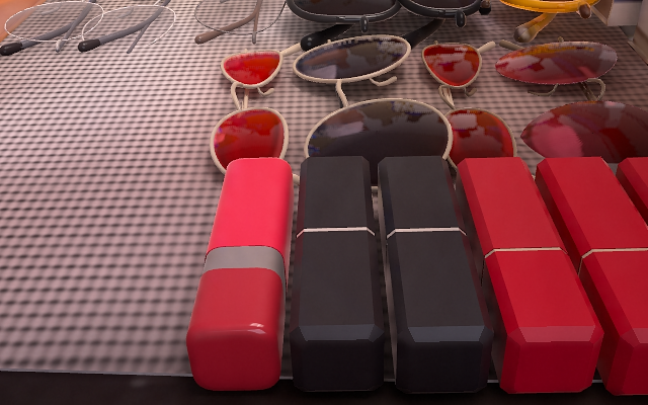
depth difference (the dark pink sunglasses at pixel (622, 138) farther than the black lipstick at pixel (458, 360))	3.6 inches.
pixel (465, 235) camera range	7.1 inches.
shallower of pixel (433, 66) and the red lipstick at pixel (230, 291)	The red lipstick at pixel (230, 291).
